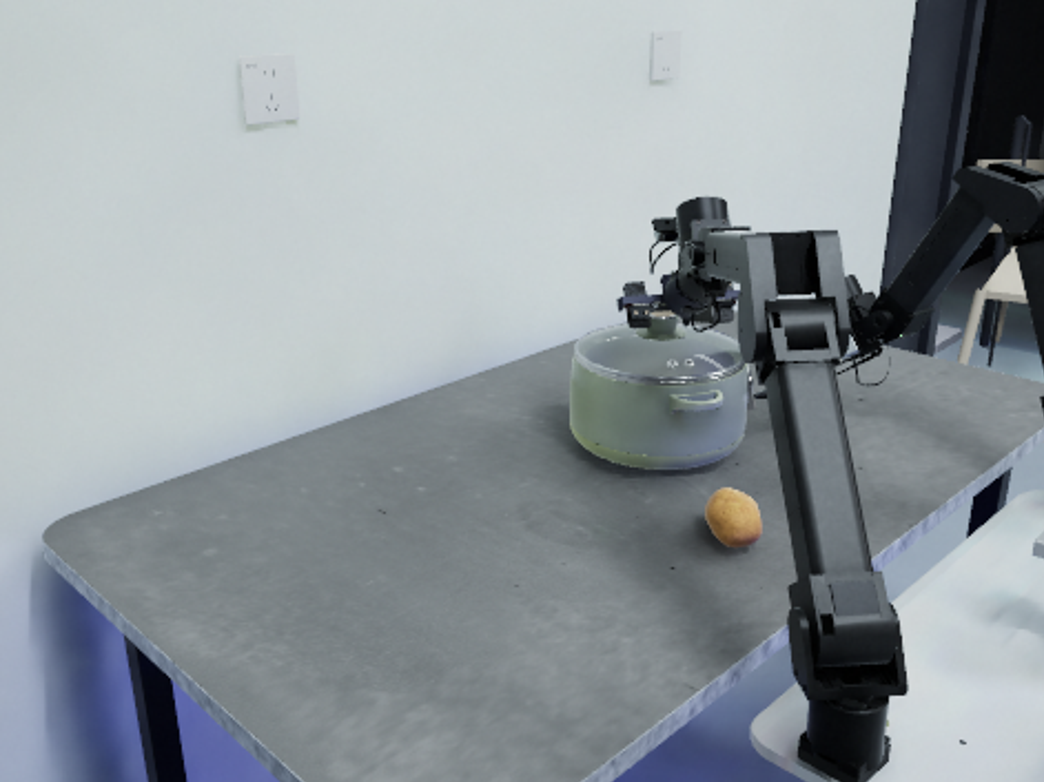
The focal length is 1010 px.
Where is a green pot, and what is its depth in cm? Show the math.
Position in the image: (708, 413)
Opposite edges: (570, 408), (746, 419)
Apparent size = sqrt((746 - 570)^2 + (419 - 408)^2) = 176 px
Real size ≈ 23.9 cm
Depth = focal length * real size / apparent size = 1010 * 23.9 / 176 = 137.2 cm
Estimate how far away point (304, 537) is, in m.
1.226
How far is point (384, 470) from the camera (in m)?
1.394
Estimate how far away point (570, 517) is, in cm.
126.1
